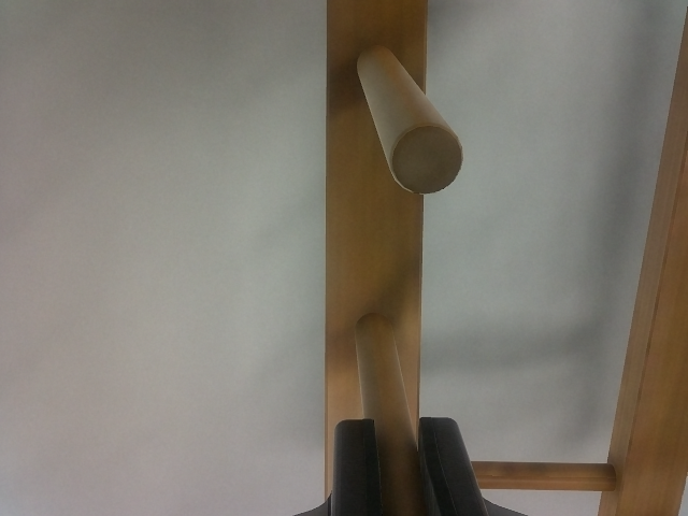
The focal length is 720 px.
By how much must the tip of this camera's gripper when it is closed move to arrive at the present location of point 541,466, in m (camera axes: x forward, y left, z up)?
(0.124, -0.058, -0.035)

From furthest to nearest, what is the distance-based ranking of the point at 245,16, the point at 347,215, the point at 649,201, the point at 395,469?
1. the point at 649,201
2. the point at 245,16
3. the point at 347,215
4. the point at 395,469

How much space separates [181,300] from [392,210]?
16.0 cm

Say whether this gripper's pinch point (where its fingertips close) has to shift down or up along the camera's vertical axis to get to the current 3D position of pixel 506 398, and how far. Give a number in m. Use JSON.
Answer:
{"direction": "down", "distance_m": 0.024}

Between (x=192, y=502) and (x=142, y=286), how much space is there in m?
0.109

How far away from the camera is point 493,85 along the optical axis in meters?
0.261

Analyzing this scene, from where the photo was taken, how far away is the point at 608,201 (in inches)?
10.88

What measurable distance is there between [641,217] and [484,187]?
62mm

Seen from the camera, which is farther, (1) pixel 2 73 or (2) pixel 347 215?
(1) pixel 2 73

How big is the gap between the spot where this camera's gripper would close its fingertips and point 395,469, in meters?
0.011

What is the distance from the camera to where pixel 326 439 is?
16.4cm

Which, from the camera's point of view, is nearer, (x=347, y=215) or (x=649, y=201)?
(x=347, y=215)

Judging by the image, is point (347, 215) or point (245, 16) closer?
point (347, 215)

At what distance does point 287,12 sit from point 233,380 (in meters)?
0.151

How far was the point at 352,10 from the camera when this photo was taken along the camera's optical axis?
0.502 feet

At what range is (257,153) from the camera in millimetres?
272

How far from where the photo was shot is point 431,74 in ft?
0.854

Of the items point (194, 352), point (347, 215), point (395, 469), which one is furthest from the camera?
point (194, 352)

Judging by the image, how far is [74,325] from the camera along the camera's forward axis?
301 millimetres

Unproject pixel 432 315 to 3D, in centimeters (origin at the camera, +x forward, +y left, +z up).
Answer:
(29.6, -3.6, -2.4)

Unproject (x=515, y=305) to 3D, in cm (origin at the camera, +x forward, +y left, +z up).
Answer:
(29.3, -7.0, -1.9)

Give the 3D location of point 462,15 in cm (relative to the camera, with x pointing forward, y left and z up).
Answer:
(25.3, -4.2, 8.5)

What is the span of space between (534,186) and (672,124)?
0.073 m

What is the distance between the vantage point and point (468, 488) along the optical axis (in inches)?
3.72

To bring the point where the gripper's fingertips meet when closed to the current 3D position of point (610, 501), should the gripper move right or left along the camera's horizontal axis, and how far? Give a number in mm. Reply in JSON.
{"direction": "right", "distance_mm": 83}

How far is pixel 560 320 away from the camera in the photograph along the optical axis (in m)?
0.295

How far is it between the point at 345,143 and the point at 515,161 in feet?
0.434
